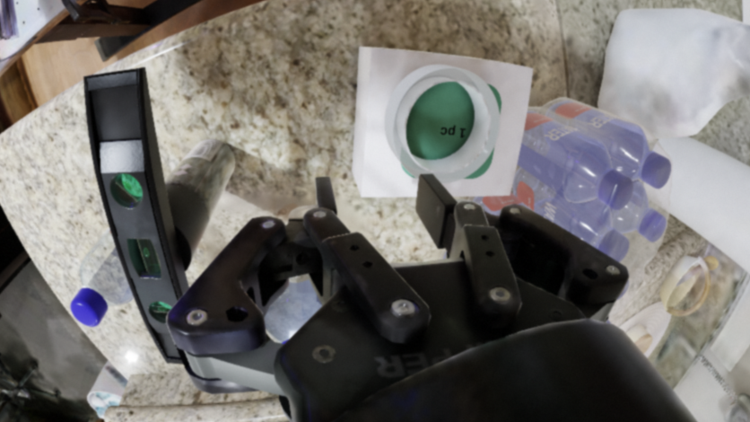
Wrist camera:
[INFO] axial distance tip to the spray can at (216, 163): 141 millimeters.
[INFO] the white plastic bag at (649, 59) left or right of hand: Right.
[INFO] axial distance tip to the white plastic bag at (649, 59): 85 millimeters.
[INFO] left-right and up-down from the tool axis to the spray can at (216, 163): Left: 117 millimeters; down: 34 millimeters.
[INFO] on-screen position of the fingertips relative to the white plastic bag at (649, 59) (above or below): Below.
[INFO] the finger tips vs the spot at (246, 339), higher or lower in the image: Higher.
